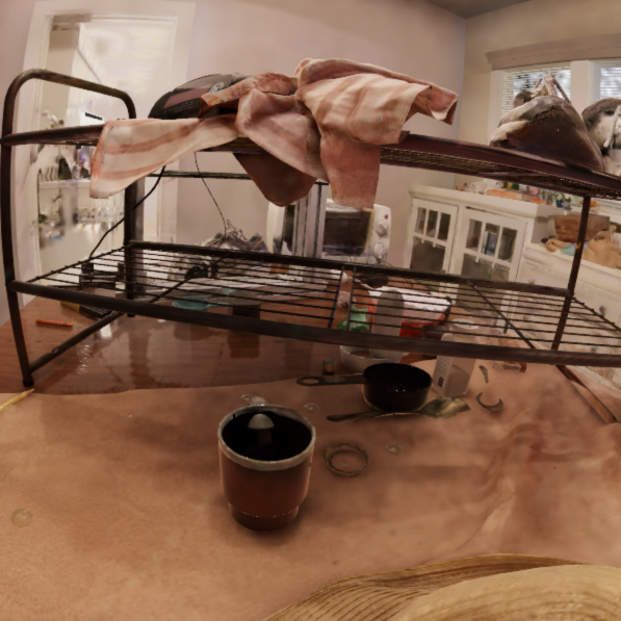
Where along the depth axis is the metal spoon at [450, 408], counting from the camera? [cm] 47.9 centimetres
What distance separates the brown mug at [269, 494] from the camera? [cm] 26.0 centimetres
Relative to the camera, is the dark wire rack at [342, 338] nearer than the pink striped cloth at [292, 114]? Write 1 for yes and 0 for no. 0
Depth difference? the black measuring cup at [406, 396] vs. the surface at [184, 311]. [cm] 9.3 centimetres
